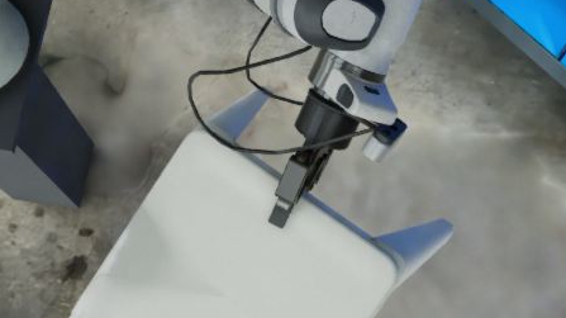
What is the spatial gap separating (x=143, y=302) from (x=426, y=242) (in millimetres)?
412

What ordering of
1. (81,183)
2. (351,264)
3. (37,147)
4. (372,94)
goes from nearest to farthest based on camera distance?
1. (372,94)
2. (351,264)
3. (37,147)
4. (81,183)

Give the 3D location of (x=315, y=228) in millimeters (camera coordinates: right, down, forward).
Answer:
(42, 88, 1102)

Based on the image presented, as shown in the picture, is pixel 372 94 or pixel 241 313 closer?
pixel 372 94

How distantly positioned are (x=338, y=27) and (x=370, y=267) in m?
0.311

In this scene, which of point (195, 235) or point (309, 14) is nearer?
point (309, 14)

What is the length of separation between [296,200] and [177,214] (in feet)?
0.542

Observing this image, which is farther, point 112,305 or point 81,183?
point 81,183

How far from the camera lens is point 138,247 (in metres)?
1.146

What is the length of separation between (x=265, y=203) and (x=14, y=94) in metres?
0.351

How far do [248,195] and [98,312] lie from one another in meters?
0.259

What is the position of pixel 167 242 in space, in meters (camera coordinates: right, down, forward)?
(-0.152, 0.110, 1.140)

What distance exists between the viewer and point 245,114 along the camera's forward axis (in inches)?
51.02

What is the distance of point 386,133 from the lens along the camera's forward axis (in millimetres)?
1029

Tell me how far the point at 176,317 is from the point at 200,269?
7.1 cm

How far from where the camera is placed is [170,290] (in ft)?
3.733

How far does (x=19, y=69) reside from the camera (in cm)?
109.4

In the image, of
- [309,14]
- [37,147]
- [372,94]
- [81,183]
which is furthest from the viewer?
[81,183]

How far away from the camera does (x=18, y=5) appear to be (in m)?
1.138

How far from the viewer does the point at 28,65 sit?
111.3 centimetres

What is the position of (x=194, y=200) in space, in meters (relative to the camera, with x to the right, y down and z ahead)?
(-0.117, 0.055, 1.135)

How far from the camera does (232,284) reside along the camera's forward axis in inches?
44.20

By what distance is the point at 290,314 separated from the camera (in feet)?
3.633
